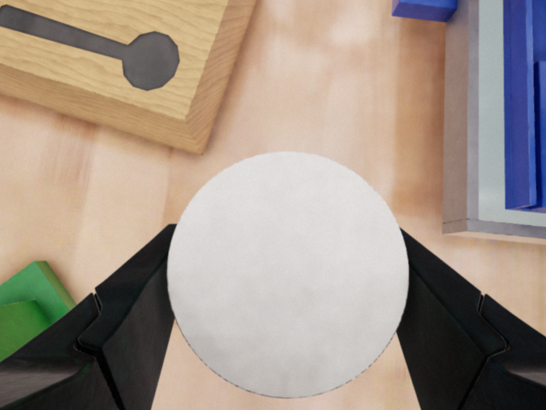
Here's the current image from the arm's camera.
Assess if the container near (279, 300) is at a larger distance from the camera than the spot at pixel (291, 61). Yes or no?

No.

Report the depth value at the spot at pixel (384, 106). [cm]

Approximately 25.0 cm.

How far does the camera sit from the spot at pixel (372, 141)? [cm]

Approximately 24.6 cm.

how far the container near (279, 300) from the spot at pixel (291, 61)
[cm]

Approximately 19.9 cm.

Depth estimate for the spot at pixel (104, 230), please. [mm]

Approximately 230 mm.

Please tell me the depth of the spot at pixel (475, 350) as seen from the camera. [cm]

Approximately 7.1 cm.

